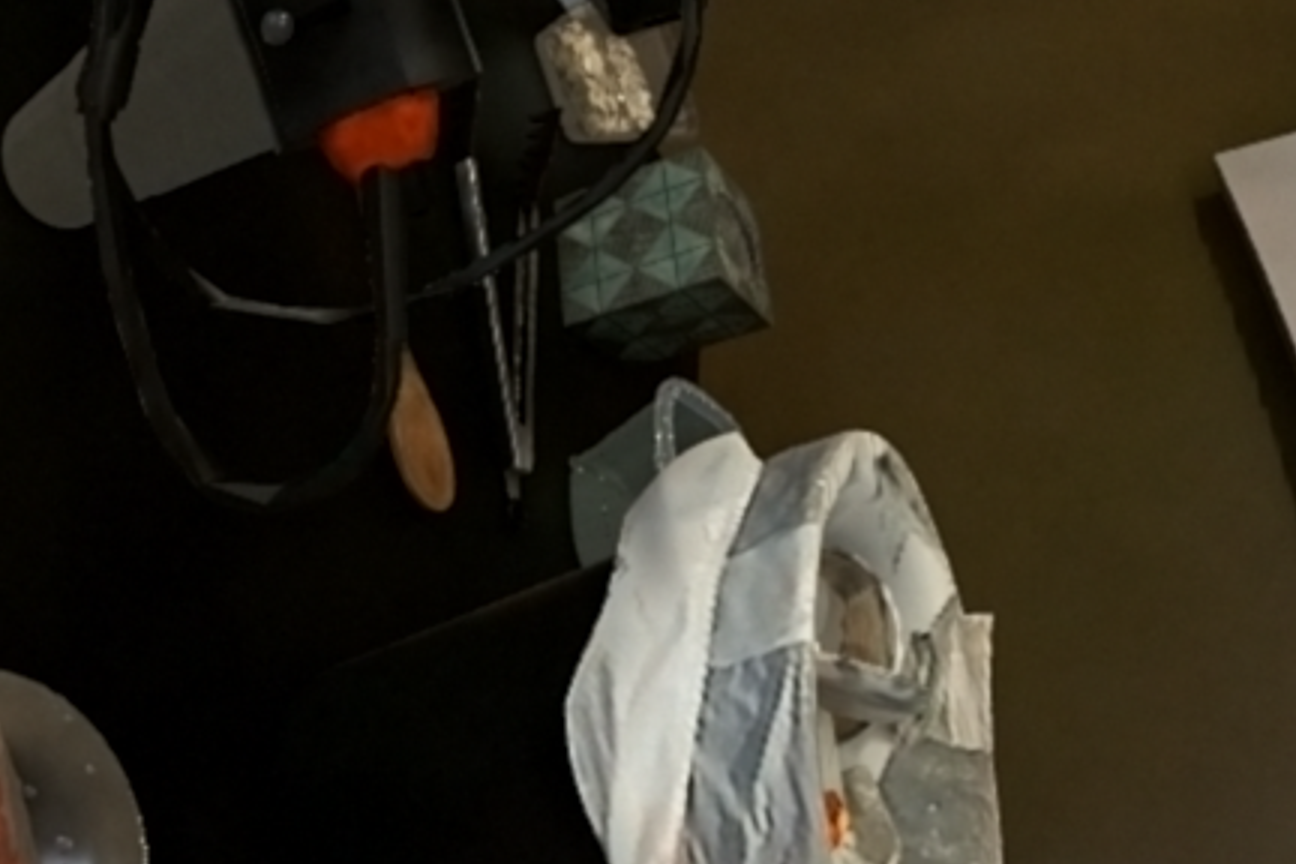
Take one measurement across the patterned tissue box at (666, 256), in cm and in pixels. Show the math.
Physical size ≈ 16.7 cm
Opposite edges: (561, 288), (758, 230)
Size in the image = √((758 − 561)² + (288 − 230)²) = 205 px
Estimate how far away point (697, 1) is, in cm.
21.9
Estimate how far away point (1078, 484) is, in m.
0.813
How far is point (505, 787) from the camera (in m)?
0.378
